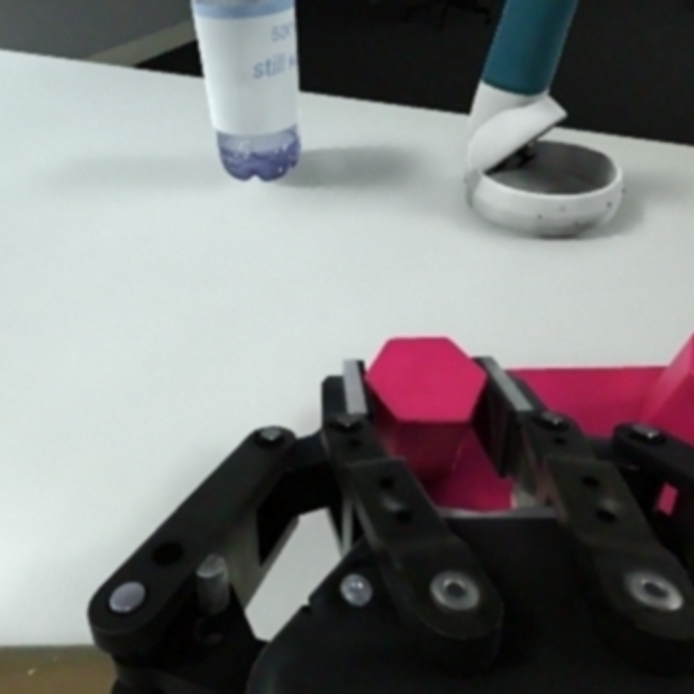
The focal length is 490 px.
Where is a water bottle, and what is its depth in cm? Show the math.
Location: (263, 87)
Endpoints: (206, 91), (298, 87)
Span in pixels = √((298 − 206)² + (91 − 87)²) = 92 px
Actual span ≈ 6.0 cm
Distance = focal length × actual span ÷ span in pixels = 490 × 6.0 ÷ 92 = 32.0 cm
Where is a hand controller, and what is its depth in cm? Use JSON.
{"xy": [494, 114], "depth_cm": 29.0}
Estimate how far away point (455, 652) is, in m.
0.06
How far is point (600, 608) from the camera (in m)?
0.07
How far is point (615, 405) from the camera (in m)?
0.18
